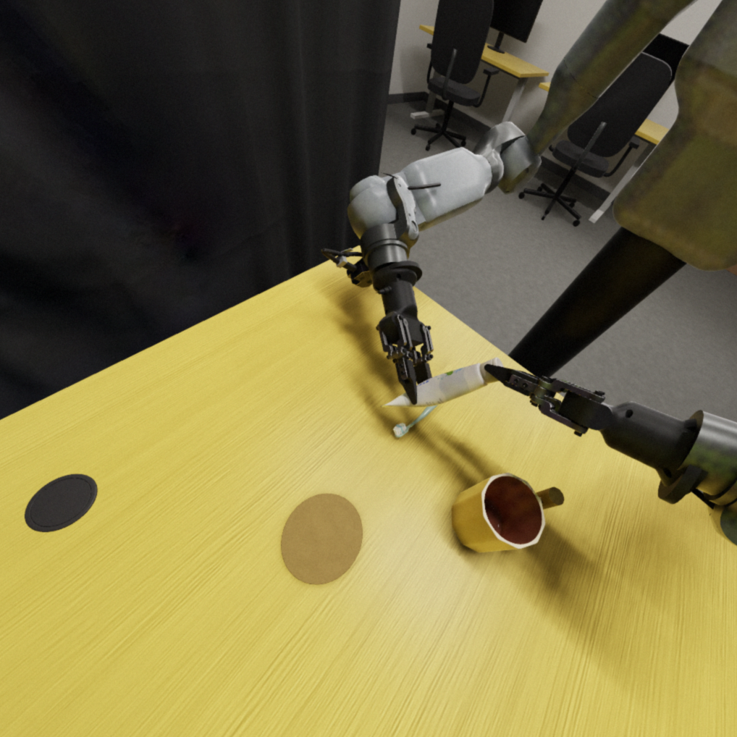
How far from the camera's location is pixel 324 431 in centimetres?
47.2

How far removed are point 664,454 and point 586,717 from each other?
347 millimetres

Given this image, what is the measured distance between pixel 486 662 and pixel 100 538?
467 mm

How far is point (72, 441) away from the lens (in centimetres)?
43.6

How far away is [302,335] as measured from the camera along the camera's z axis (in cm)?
56.7

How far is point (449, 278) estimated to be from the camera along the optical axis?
6.173ft

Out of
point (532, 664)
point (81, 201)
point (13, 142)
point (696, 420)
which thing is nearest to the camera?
point (696, 420)

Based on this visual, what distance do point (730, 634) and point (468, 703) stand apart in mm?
414

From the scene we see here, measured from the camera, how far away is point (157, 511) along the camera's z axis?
1.313 ft

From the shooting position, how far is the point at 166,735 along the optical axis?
30.5 centimetres

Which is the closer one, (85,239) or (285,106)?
(85,239)

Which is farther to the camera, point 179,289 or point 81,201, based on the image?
point 179,289

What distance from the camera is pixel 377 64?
1.03 m

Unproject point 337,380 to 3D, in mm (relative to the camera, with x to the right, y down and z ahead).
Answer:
(-40, 17, 523)

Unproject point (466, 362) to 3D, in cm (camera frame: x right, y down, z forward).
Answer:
(21.3, -1.7, 57.6)

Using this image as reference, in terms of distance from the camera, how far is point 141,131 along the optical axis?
725mm

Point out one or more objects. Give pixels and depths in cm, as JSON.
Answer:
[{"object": "tan cup", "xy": [494, 525], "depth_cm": 41.4}, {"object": "round brown coaster", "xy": [329, 543], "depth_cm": 39.0}, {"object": "white toothpaste tube", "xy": [467, 375], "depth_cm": 34.6}]

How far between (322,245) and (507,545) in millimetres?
1427
